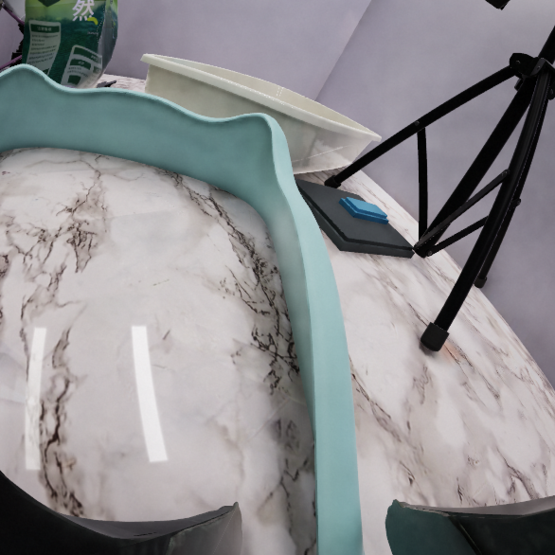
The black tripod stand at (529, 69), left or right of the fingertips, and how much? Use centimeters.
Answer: It comes to 23.5 centimeters to the right.
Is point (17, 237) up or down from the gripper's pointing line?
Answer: It's up.
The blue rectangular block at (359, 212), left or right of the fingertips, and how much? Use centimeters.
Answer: It comes to 6.0 centimeters to the right.
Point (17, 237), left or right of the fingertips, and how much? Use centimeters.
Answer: It comes to 17.9 centimeters to the left.
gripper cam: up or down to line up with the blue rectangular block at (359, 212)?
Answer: That's a move up.
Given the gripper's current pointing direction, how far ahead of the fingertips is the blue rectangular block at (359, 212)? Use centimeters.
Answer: 27.5 centimeters along the approach axis.
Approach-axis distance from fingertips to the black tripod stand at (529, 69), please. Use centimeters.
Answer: 15.7 centimeters from the fingertips.
